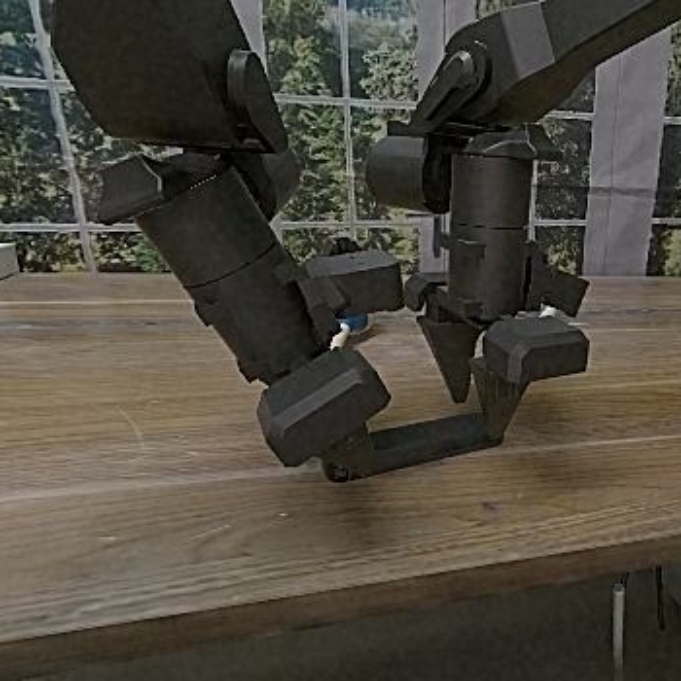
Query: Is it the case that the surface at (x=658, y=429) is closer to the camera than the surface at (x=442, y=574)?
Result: no
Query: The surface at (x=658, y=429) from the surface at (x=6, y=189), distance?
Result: 95.5 cm
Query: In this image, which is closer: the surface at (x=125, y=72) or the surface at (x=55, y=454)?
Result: the surface at (x=125, y=72)
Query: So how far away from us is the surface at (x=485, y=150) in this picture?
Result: 32.7 cm
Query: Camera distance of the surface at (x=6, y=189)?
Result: 96.0 cm
